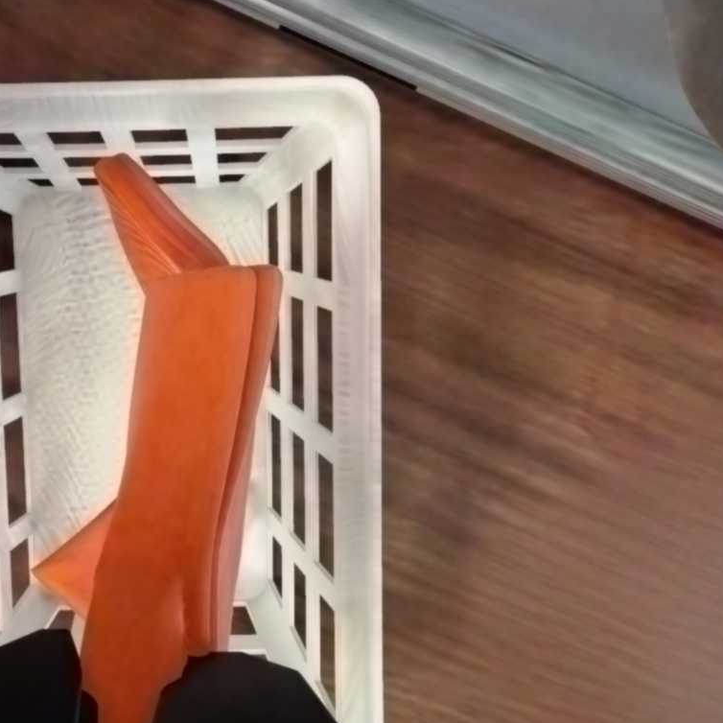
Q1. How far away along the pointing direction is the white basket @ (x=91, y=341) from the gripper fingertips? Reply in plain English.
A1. It's 160 millimetres.

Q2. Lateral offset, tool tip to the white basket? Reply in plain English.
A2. 28 millimetres to the left to line up with the white basket.

